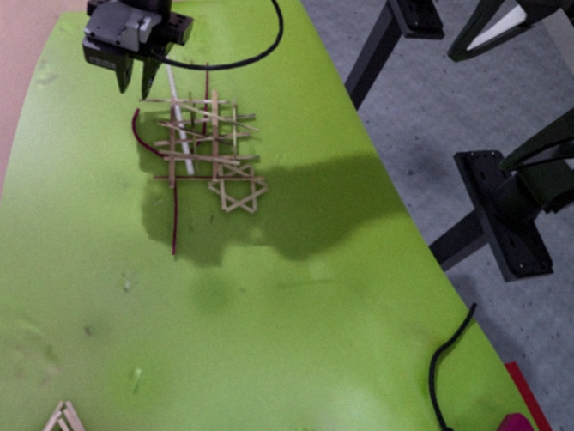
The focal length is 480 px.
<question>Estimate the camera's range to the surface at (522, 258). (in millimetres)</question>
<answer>656</answer>
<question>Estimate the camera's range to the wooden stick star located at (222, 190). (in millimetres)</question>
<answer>597</answer>
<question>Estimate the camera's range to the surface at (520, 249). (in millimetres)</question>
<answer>662</answer>
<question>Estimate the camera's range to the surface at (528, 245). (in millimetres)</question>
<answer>669</answer>
